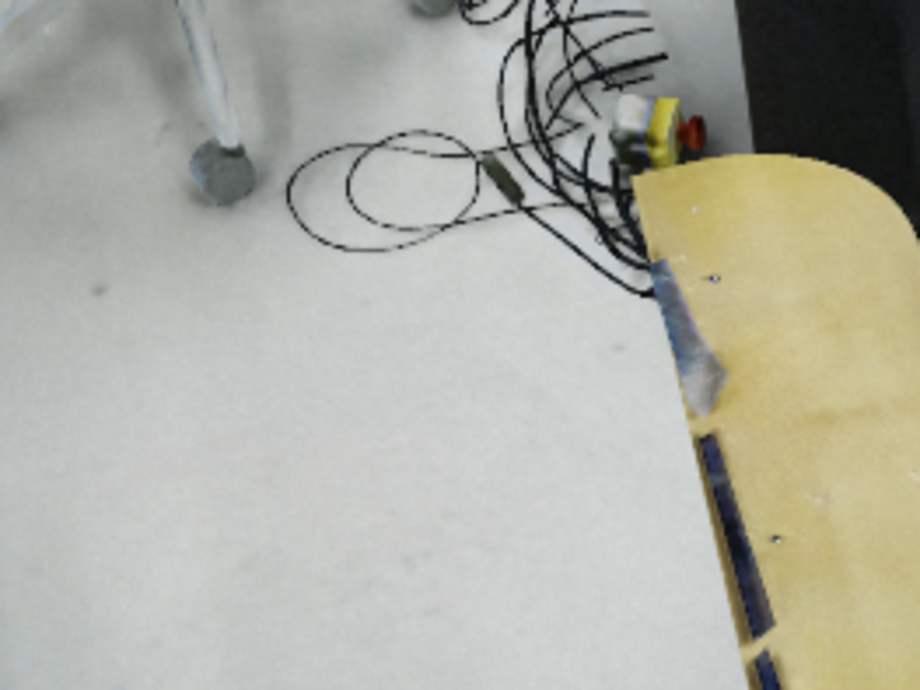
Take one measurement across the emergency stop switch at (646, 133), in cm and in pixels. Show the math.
Real size ≈ 11.1 cm
Opposite edges: (609, 133), (706, 133)
Size in pixels = 706 - 609 = 97 px
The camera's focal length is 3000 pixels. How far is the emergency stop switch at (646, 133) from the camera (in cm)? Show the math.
Distance from the camera = focal length × real size / size in pixels = 3000 × 11.1 / 97 = 343.3 cm
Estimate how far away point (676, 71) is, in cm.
351.6
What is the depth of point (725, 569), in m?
1.820
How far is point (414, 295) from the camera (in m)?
3.355
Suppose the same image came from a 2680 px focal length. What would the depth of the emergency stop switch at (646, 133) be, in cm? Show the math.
Distance from the camera = focal length × real size / size in pixels = 2680 × 11.1 / 97 = 306.7 cm
